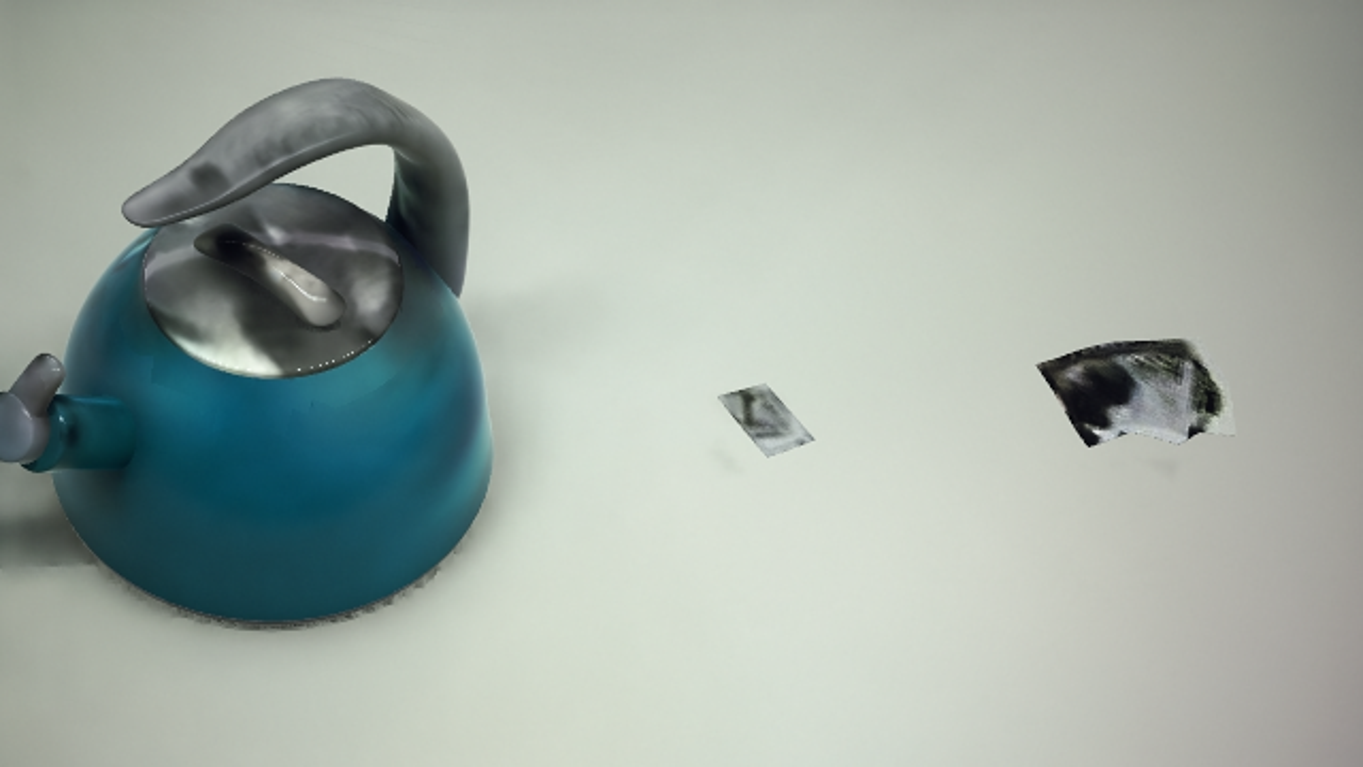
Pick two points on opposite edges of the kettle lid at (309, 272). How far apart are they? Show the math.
Actual size: about 6.8 cm
Edge pixels: (161, 332), (391, 240)
Size in pixels = sqrt((391 - 161)^2 + (332 - 240)^2) = 248 px
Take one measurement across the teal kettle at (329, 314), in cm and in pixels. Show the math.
Actual size: about 14.8 cm
Edge pixels: (147, 596), (446, 134)
Size in pixels = sqrt((446 - 147)^2 + (596 - 134)^2) = 550 px
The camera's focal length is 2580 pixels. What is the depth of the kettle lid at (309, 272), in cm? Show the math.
Depth = focal length * actual size / size in pixels = 2580 * 6.8 / 248 = 70.7 cm
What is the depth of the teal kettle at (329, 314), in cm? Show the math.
Depth = focal length * actual size / size in pixels = 2580 * 14.8 / 550 = 69.4 cm
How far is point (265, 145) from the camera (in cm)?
64.2
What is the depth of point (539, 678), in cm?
69.8
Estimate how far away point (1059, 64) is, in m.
0.895
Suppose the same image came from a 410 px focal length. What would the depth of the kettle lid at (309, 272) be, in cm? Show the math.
Depth = focal length * actual size / size in pixels = 410 * 6.8 / 248 = 11.2 cm
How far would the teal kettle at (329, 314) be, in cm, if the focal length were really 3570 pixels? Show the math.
Depth = focal length * actual size / size in pixels = 3570 * 14.8 / 550 = 96.1 cm
